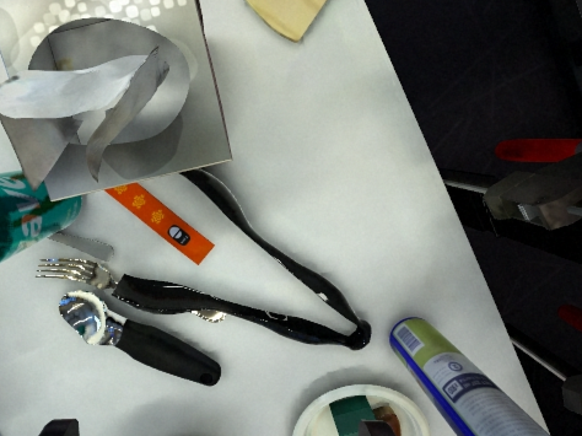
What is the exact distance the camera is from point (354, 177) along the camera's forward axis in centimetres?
31.6

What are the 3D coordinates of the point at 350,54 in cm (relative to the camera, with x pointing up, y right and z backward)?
(16.0, 5.1, -28.0)

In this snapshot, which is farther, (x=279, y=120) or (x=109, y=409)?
(x=109, y=409)

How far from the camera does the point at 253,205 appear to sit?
30.1cm

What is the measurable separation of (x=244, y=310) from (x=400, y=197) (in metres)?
0.198

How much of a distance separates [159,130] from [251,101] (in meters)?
0.112

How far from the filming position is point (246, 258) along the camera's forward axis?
0.315m

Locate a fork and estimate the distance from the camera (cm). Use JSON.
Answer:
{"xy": [102, 274], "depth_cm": 27.9}

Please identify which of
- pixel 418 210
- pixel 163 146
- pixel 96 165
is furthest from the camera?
pixel 418 210

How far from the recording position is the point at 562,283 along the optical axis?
1.413 m

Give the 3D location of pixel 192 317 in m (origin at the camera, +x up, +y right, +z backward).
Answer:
(-0.103, -0.115, -0.320)

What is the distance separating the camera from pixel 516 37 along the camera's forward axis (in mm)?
1103

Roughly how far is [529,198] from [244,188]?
216 mm

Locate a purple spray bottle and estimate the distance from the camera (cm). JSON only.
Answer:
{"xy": [462, 387], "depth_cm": 28.9}

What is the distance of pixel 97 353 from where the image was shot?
0.308 metres

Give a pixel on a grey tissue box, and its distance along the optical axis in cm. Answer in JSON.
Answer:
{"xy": [149, 105], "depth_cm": 18.1}

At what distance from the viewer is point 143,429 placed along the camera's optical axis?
0.345 metres

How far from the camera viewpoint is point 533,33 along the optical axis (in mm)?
1112

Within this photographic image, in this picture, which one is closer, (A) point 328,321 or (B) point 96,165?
(B) point 96,165

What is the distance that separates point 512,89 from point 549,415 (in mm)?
1315
